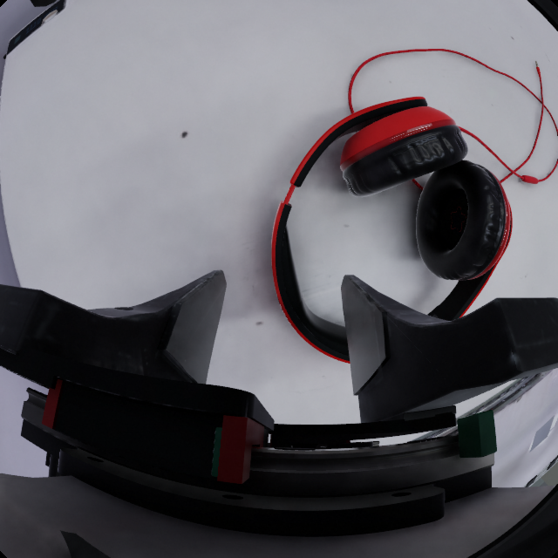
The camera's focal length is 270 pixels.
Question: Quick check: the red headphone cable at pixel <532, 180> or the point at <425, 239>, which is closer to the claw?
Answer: the point at <425, 239>

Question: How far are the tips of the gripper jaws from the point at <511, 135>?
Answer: approximately 13in

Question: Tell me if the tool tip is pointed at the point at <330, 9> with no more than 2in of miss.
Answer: nope

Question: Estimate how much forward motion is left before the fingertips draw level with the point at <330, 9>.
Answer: approximately 9in

